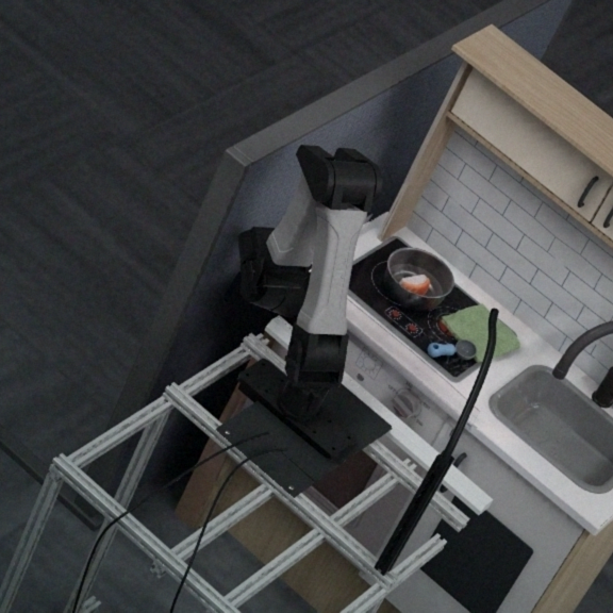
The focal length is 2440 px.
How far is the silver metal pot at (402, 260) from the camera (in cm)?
413.7
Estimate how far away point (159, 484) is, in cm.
445.3
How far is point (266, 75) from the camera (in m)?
5.457
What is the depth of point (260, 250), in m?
3.852
